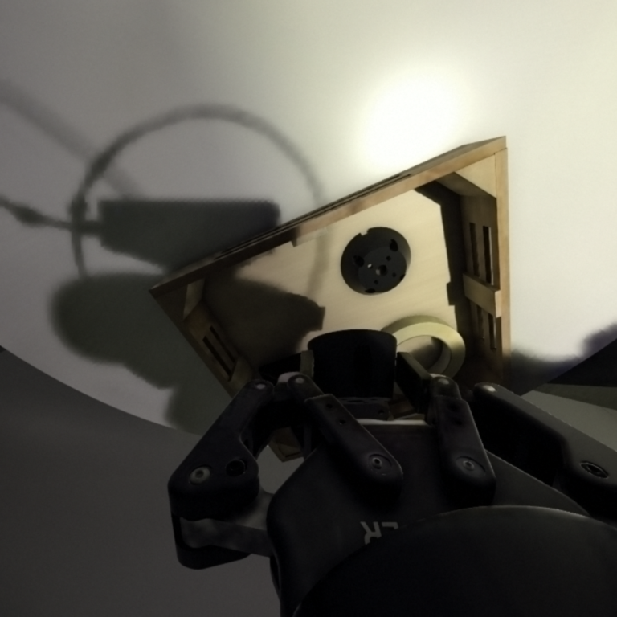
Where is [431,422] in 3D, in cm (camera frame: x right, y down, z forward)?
(5.0, 4.7, 10.0)

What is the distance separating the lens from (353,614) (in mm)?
33

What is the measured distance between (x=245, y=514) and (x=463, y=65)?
307mm

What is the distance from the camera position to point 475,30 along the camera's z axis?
18.3 centimetres

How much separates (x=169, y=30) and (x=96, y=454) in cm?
76.4

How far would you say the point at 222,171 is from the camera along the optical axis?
0.721 ft

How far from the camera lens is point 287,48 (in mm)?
184

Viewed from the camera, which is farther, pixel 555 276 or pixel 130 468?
pixel 130 468

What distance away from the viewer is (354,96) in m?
0.198

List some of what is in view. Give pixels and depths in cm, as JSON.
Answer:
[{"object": "cream tape roll", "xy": [447, 360], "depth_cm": 30.5}]

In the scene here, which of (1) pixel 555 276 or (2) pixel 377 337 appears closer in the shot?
(2) pixel 377 337

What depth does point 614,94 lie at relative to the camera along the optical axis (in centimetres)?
20.2

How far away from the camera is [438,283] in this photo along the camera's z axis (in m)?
0.275

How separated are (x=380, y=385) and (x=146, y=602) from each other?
627 millimetres

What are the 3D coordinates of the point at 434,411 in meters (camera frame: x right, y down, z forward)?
(0.050, 0.041, 0.097)

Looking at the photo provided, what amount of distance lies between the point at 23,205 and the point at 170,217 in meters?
0.132

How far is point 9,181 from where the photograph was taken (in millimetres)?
219

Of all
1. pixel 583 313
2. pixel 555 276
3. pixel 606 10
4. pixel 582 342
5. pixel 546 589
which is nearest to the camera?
pixel 546 589
